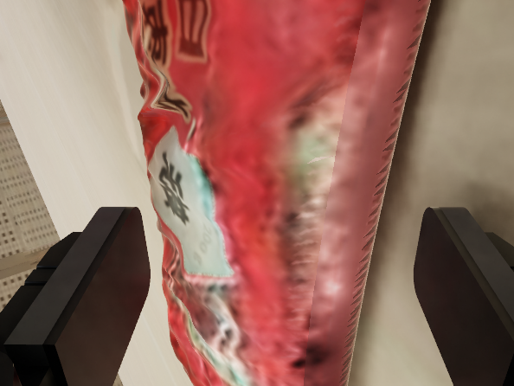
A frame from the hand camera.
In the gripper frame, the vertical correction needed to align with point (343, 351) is 50 mm down.
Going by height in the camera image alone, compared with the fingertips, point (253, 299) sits lower.
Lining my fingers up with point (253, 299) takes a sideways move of 8 mm left.
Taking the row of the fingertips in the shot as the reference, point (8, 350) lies below it.
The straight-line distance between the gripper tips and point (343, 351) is 56 mm.
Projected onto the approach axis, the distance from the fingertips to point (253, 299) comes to 22 mm.
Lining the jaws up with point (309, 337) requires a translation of 8 mm right and 42 mm down.
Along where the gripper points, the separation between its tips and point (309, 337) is 15 mm.
